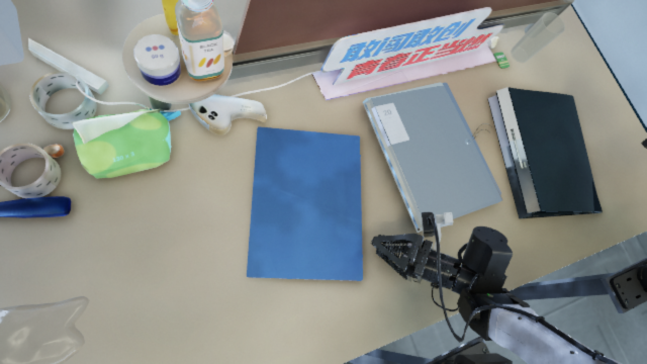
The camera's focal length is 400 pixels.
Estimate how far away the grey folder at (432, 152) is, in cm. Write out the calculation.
Physical size ≈ 30.7 cm
Opposite edges: (406, 91), (459, 216)
Size in pixels = √((459 - 406)² + (216 - 91)²) = 136 px
Depth = focal length · physical size / size in pixels = 400 · 30.7 / 136 = 90.3 cm
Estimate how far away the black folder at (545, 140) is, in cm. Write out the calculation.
Physical size ≈ 31.1 cm
Opposite edges: (533, 91), (564, 213)
Size in pixels = √((564 - 533)² + (213 - 91)²) = 126 px
Depth = focal length · physical size / size in pixels = 400 · 31.1 / 126 = 98.7 cm
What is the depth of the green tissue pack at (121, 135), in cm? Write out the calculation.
Physical size ≈ 11.2 cm
Opposite edges: (118, 114), (129, 173)
Size in pixels = √((129 - 118)² + (173 - 114)²) = 60 px
Depth = focal length · physical size / size in pixels = 400 · 11.2 / 60 = 74.7 cm
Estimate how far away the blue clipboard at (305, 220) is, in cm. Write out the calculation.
Physical size ≈ 31.0 cm
Opposite edges: (304, 278), (308, 131)
Size in pixels = √((308 - 304)² + (278 - 131)²) = 147 px
Depth = focal length · physical size / size in pixels = 400 · 31.0 / 147 = 84.4 cm
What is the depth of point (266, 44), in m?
0.76
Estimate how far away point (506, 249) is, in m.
0.64
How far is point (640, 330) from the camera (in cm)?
175.8
